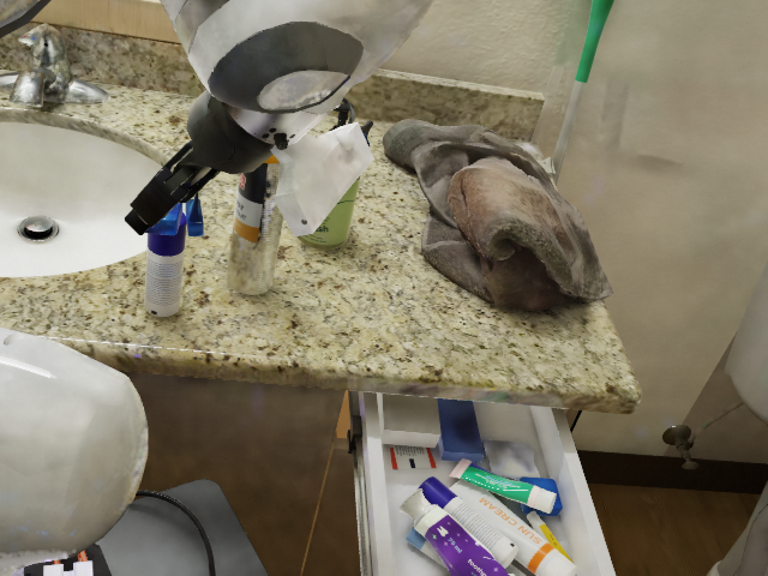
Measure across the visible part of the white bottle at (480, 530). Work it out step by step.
Physical size ≈ 12.2 cm
Opposite edges: (423, 481), (513, 559)
Size in the image = √((513 - 423)² + (559 - 481)²) = 119 px
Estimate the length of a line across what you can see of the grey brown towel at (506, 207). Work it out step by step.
Physical size ≈ 18.9 cm
Opposite edges: (421, 243), (554, 188)
Size in the image = √((554 - 421)² + (243 - 188)²) = 144 px
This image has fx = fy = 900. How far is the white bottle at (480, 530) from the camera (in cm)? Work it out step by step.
Depth = focal length · physical size / size in the image = 900 · 12.2 / 119 = 92.3 cm
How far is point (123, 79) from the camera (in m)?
1.309
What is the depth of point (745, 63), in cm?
139.6
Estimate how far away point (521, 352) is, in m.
1.030
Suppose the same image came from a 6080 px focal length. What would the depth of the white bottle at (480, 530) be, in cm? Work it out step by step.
Depth = focal length · physical size / size in the image = 6080 · 12.2 / 119 = 623.3 cm
